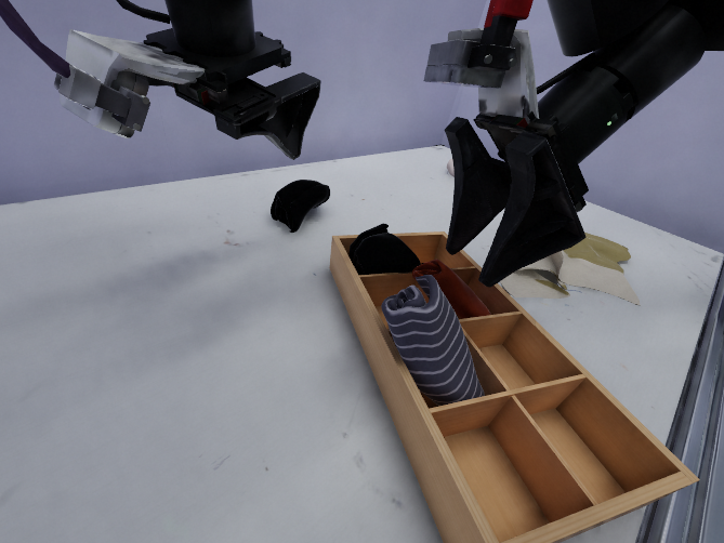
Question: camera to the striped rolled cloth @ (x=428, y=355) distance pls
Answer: Approximately 23 centimetres

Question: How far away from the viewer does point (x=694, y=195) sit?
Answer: Approximately 71 centimetres

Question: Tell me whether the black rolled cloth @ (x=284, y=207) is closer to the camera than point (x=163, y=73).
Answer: No

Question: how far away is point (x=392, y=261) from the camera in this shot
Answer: Approximately 33 centimetres

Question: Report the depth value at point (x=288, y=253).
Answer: Approximately 41 centimetres

